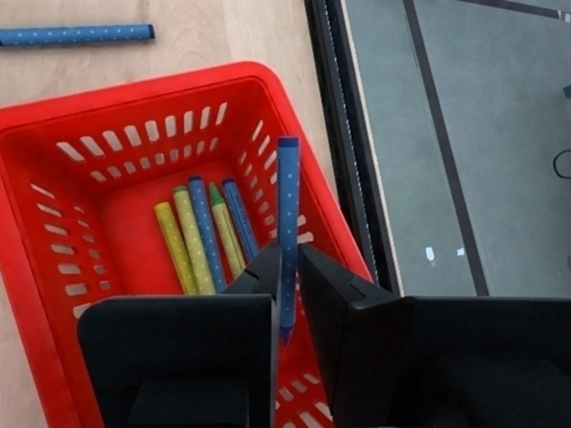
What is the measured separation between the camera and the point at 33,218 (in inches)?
3.33

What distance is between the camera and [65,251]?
0.13m

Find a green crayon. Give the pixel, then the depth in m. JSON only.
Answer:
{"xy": [223, 231], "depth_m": 0.147}

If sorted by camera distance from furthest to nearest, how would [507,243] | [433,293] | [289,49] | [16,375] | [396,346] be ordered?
[507,243] > [433,293] > [289,49] > [16,375] > [396,346]

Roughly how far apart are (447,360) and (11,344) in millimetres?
166

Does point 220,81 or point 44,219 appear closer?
point 44,219

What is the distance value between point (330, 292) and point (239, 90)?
9.3 cm

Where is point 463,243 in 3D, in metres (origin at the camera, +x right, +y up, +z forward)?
(0.784, -0.130, 1.361)

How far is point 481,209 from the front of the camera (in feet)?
4.74

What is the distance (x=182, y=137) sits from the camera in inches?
5.06

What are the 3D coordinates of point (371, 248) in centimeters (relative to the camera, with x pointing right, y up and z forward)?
(4.8, -2.0, 16.9)

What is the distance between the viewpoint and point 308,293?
9.4cm

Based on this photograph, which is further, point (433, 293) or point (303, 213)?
point (433, 293)

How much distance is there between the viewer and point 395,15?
5.059ft

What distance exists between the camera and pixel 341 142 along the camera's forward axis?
0.18 metres

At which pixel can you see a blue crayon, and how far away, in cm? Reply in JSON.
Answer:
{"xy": [289, 186], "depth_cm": 9.8}

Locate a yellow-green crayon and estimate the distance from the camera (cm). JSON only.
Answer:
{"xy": [203, 282], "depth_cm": 13.4}

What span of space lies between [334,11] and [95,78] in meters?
0.17

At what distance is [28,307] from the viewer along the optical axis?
7.4 cm

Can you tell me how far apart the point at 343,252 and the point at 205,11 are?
0.601ft
